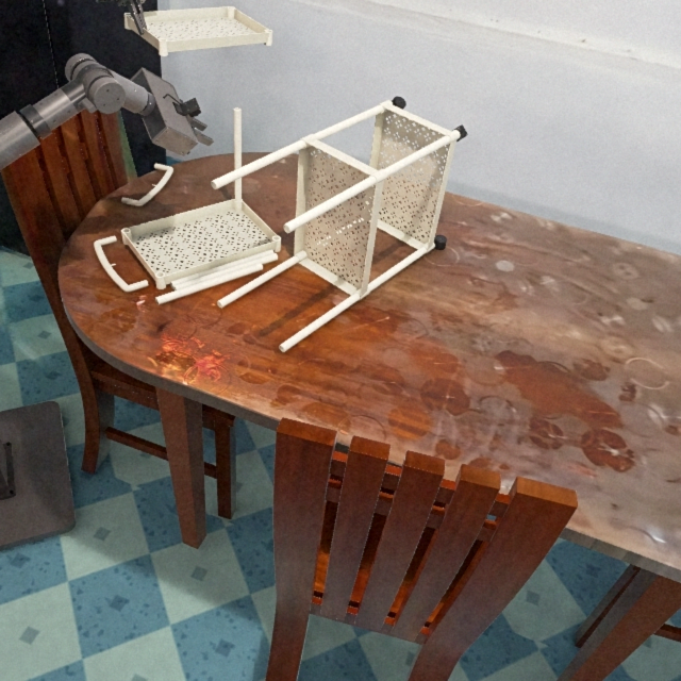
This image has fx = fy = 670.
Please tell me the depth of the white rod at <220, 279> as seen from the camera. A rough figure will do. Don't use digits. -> One hundred forty-two centimetres
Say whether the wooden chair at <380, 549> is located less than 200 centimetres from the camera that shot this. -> Yes
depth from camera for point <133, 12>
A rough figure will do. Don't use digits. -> One hundred fifty-two centimetres
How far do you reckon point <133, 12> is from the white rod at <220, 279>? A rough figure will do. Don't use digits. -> Sixty-six centimetres
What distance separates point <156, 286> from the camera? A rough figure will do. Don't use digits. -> One hundred forty centimetres
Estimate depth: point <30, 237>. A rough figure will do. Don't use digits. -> One hundred forty-four centimetres
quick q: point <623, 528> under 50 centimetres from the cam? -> No
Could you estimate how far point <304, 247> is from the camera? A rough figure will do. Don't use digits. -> One hundred fifty centimetres
